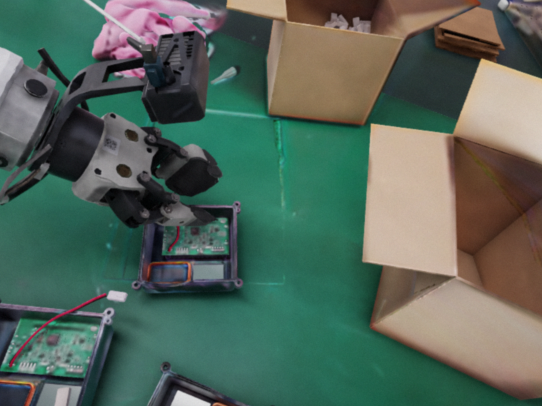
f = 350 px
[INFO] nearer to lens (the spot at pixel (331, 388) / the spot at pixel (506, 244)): spot at pixel (331, 388)
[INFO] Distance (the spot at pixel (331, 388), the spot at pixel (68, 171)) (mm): 288
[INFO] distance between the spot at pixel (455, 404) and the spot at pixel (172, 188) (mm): 345
